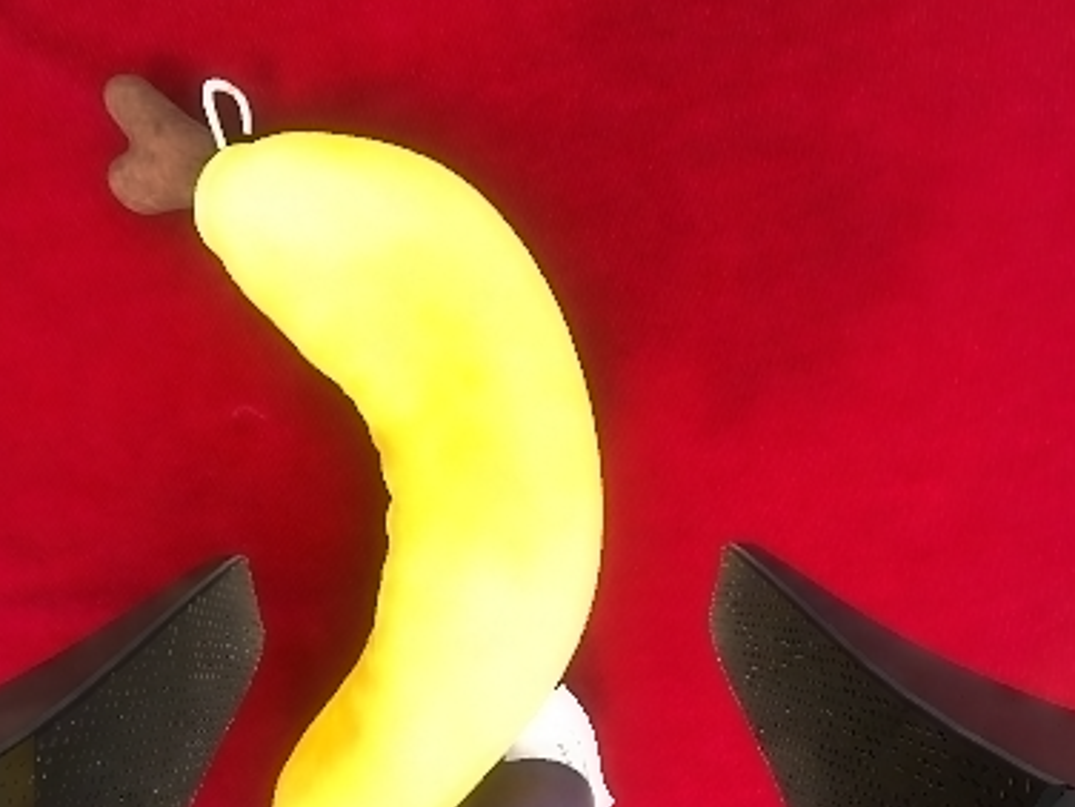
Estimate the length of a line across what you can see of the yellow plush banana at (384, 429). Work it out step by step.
Actual span ≈ 13.6 cm
Endpoints: (308, 132), (475, 784)
Apparent span = √((475 - 308)² + (784 - 132)²) = 673 px
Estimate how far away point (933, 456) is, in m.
0.170
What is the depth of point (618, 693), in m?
0.182
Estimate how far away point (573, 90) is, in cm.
14.0
